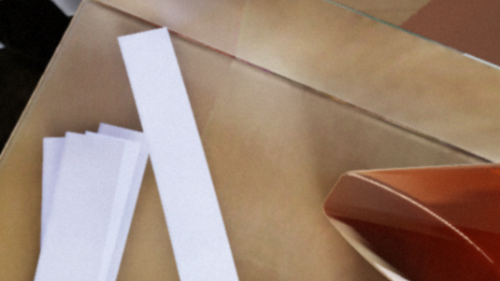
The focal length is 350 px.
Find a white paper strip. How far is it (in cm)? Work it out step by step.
Location: (191, 245)
Edge pixels: (156, 180), (208, 167)
Span in pixels = sqrt((208 - 156)**2 + (180 - 167)**2) = 54 px
Physical span ~ 1.9 cm
Distance = focal length * physical span / span in pixels = 350 * 1.9 / 54 = 12.3 cm
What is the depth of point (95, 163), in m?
0.118
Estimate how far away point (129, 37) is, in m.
0.128
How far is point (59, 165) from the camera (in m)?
0.117
